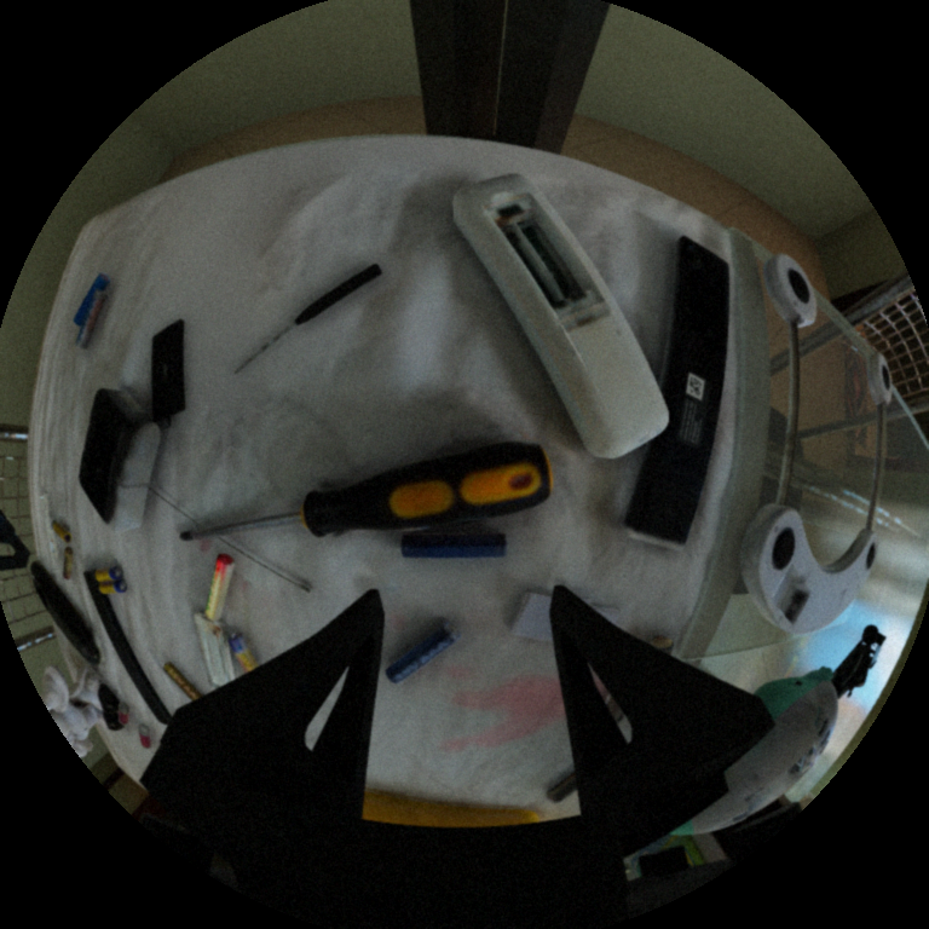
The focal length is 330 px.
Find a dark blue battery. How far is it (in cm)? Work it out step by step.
Pixel: (462, 544)
Edges: (401, 546), (509, 546)
Span in the image = 509 - 401 = 108 px
True span ~ 4.3 cm
Distance = focal length * true span / span in the image = 330 * 4.3 / 108 = 13.1 cm
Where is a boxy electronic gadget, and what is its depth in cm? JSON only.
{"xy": [136, 442], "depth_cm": 11.4}
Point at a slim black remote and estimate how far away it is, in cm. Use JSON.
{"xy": [705, 348], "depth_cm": 12.5}
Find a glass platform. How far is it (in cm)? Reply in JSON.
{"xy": [818, 373], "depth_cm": 13.3}
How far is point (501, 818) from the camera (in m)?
0.143
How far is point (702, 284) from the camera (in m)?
0.127
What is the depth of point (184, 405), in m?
0.136
